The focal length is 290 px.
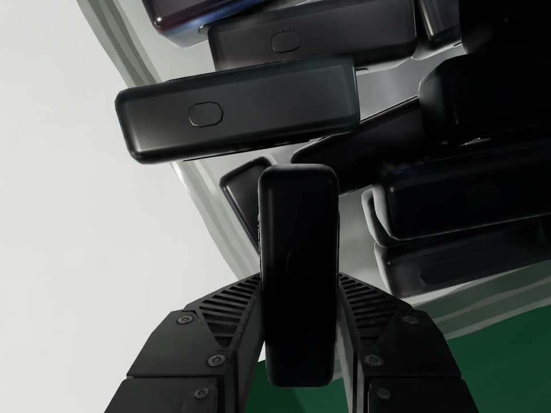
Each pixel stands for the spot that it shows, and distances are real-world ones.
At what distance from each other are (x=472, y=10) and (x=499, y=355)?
0.856ft

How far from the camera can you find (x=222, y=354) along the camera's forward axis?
8.1cm

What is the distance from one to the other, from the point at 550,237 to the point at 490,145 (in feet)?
0.217

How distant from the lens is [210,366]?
0.076 metres

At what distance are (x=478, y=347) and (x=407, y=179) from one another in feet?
0.696

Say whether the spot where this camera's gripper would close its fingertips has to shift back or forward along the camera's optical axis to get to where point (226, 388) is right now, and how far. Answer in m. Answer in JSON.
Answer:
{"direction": "back", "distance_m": 0.070}

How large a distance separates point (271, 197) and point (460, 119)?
0.075 m

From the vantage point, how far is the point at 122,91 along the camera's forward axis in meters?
0.121

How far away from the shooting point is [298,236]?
0.360 feet

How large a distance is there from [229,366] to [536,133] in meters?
0.144

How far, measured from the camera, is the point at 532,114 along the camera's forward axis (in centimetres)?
9.5

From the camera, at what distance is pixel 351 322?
9.3 centimetres

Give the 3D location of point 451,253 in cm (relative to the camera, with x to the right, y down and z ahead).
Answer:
(9.5, 2.6, 14.6)

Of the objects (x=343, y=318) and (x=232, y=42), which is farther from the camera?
(x=232, y=42)

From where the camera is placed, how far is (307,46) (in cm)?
13.2

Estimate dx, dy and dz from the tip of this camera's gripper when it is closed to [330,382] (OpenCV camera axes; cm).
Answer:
(3.6, 10.7, 10.3)

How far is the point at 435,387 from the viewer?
0.204 ft

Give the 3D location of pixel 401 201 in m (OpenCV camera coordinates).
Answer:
(0.050, -0.002, 0.109)

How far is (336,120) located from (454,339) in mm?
222

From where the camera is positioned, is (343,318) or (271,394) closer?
(343,318)

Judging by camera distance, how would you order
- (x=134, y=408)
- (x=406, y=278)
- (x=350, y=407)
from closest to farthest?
(x=134, y=408), (x=350, y=407), (x=406, y=278)

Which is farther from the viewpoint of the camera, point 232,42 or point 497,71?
point 232,42

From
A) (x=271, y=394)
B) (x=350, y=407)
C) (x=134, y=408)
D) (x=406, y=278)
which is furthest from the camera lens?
(x=271, y=394)

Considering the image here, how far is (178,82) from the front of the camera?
0.117 meters

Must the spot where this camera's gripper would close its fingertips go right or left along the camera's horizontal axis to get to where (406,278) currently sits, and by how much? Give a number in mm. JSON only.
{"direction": "right", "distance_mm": 59}

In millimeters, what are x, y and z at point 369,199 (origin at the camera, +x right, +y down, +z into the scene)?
(51, -4, 151)

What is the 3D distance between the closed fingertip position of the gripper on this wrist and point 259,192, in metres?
0.064
